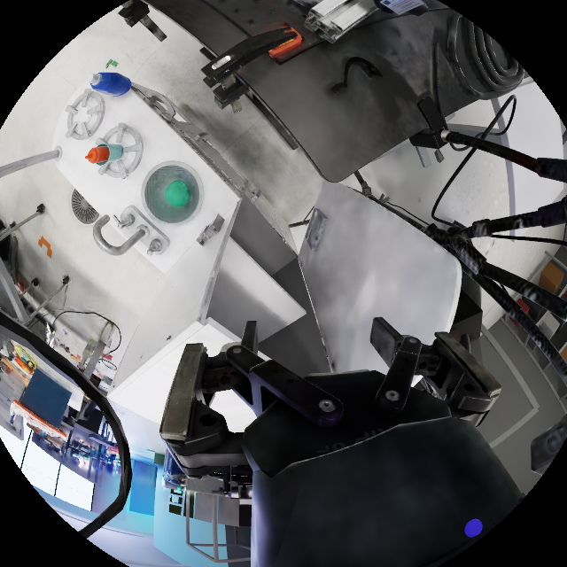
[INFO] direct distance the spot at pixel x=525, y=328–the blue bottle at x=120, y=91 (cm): 78.9
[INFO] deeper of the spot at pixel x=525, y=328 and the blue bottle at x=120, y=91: blue bottle at x=120, y=91
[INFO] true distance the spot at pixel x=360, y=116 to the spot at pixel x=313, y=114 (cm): 5.6
